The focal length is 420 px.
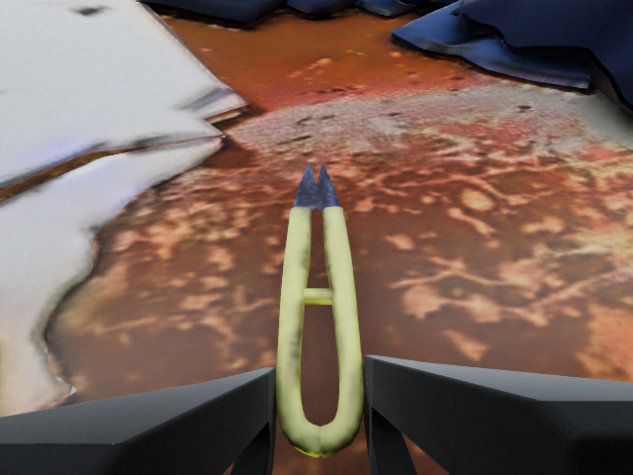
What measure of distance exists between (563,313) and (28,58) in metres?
0.316

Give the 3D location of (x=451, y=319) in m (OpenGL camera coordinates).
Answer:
(0.046, -0.028, -0.141)

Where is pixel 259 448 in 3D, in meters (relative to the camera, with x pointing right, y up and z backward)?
(-0.012, -0.043, -0.085)

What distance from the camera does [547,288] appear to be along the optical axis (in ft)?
0.492

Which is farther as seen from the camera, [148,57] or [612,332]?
[148,57]

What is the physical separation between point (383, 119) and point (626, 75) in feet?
0.433

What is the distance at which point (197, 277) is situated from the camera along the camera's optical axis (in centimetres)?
15.5

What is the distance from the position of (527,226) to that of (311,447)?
133 millimetres

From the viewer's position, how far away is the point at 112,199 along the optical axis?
0.589 ft

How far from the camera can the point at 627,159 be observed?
203 millimetres

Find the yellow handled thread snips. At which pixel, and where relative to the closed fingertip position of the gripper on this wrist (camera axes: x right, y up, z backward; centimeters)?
(315,443), offset (-0.1, -0.5, 1.6)

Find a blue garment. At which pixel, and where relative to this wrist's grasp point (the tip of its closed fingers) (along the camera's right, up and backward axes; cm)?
(440,28), offset (8.6, 18.3, -19.1)

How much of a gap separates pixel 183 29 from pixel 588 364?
33.8cm

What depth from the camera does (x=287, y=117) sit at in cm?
23.3

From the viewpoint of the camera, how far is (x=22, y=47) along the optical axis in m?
0.266

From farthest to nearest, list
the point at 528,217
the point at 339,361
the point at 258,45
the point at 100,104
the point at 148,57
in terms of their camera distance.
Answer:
the point at 258,45 → the point at 148,57 → the point at 100,104 → the point at 528,217 → the point at 339,361

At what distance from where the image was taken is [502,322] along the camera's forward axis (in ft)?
0.461

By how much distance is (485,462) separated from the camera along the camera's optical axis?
0.035 m

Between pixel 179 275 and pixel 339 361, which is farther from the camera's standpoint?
pixel 179 275
